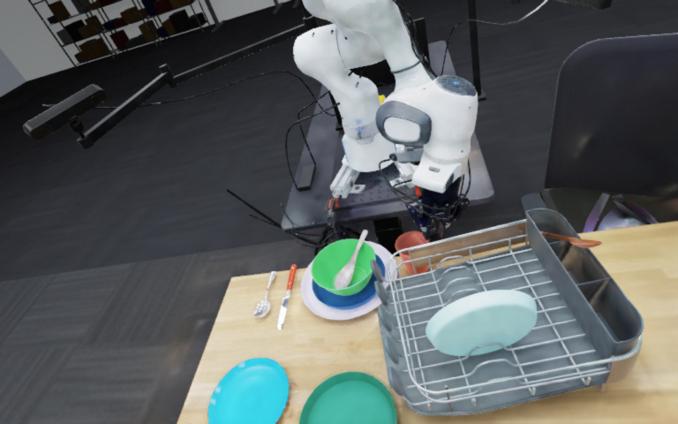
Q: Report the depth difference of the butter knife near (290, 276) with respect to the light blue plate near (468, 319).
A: about 0.43 m
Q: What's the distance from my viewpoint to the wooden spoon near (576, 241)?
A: about 0.67 m
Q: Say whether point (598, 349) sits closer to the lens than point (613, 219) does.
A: yes
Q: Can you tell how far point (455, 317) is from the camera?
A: about 0.61 m
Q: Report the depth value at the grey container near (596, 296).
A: about 0.67 m
